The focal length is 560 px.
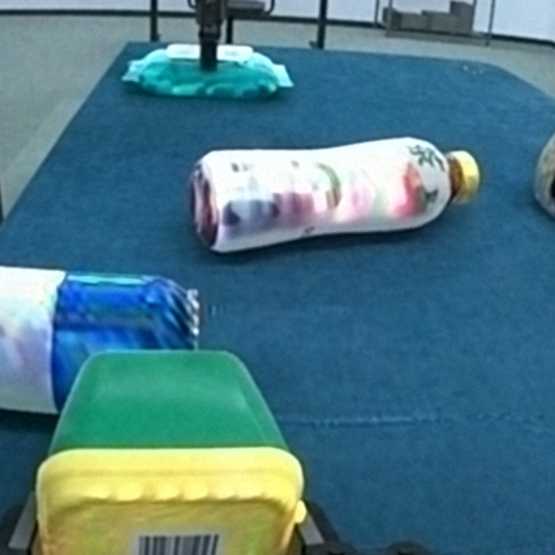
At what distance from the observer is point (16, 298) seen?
0.213 m

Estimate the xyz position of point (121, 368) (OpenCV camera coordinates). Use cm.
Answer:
(-4.8, 3.0, 17.5)

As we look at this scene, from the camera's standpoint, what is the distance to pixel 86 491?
12.7cm

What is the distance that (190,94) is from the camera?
644 millimetres

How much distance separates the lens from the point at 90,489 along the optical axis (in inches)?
5.04

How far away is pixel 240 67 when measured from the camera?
2.081 feet

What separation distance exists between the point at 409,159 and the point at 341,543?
0.959 feet

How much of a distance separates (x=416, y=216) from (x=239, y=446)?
0.287m

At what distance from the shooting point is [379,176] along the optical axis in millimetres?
377

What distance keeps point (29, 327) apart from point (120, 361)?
5.6 centimetres

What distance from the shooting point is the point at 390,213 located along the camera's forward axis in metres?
0.389

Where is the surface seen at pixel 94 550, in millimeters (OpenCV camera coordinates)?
(-45, 79, 140)

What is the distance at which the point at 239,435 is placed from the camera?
152 millimetres

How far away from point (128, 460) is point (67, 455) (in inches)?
0.62
